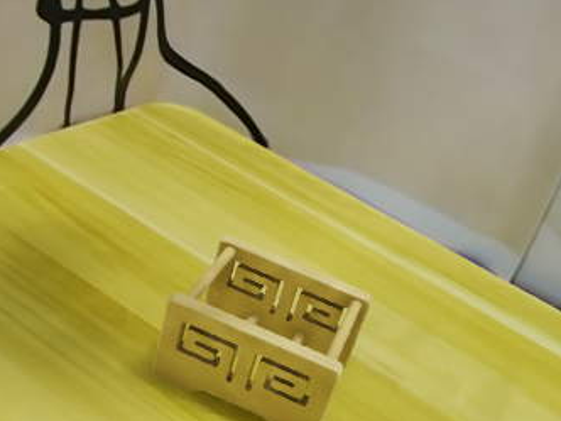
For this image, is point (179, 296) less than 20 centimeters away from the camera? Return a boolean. False
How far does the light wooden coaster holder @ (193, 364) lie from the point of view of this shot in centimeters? 41.7 centimeters.
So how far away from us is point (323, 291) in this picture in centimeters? 45.0 centimeters.
